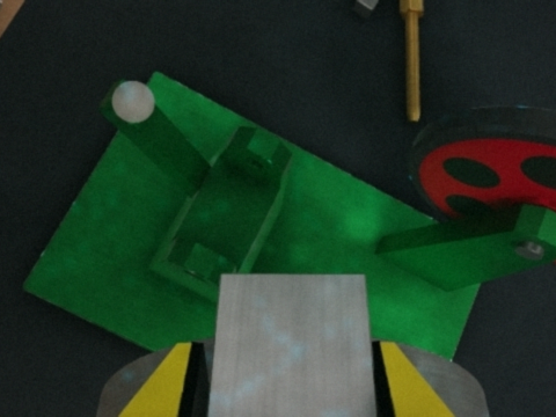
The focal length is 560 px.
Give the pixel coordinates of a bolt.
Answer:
[412, 8]

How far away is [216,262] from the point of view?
0.206 metres

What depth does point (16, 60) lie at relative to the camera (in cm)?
31.3

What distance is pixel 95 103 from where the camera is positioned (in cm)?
31.6

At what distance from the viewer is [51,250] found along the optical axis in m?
0.284

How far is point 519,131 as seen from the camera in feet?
0.565

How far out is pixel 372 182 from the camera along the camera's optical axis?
0.336 m

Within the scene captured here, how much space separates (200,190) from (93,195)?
0.276ft

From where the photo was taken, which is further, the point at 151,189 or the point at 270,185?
the point at 151,189

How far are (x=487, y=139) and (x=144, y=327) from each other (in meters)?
0.188

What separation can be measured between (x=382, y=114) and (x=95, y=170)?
0.564 ft

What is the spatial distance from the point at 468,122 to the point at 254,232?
9.8cm

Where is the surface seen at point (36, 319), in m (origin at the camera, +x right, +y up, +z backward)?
(-0.122, -0.056, -0.288)

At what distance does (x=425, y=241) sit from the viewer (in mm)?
263

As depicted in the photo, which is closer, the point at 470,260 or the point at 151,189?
the point at 470,260

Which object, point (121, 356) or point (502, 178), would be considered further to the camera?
point (121, 356)

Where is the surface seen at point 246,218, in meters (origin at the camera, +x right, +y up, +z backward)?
(-0.013, -0.004, -0.239)

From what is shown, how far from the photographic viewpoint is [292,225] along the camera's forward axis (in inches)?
12.16
